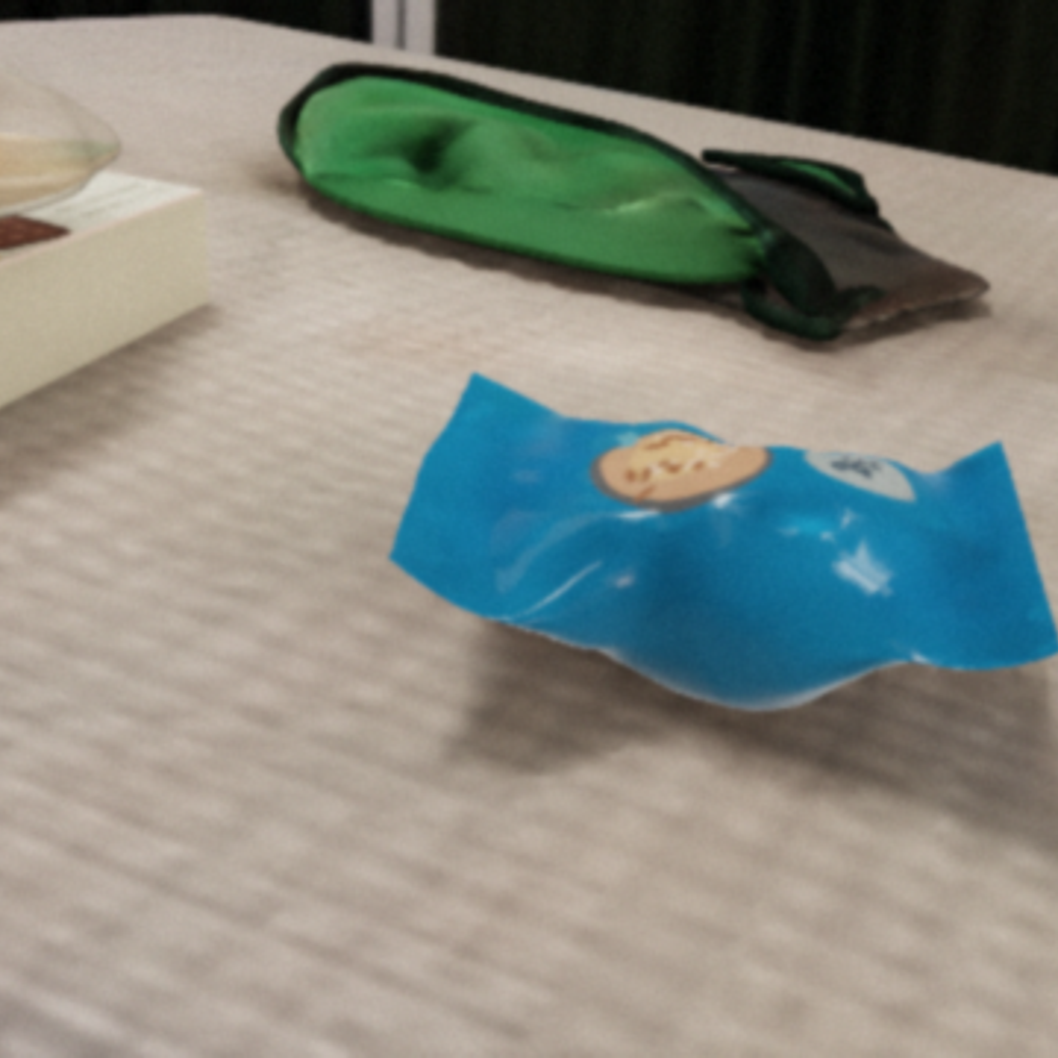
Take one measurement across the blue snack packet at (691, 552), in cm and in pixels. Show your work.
True size ≈ 8.8 cm
Opposite edges: (402, 515), (1045, 598)
Size in the image = √((1045 − 402)² + (598 − 515)²) = 648 px
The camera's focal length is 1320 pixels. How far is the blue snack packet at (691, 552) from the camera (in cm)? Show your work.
Distance = focal length × true size ÷ size in the image = 1320 × 8.8 ÷ 648 = 17.9 cm
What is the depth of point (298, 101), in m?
0.448
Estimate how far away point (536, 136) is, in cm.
44.9
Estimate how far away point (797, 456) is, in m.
0.191
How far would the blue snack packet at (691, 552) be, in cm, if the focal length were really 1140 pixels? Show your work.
Distance = focal length × true size ÷ size in the image = 1140 × 8.8 ÷ 648 = 15.5 cm
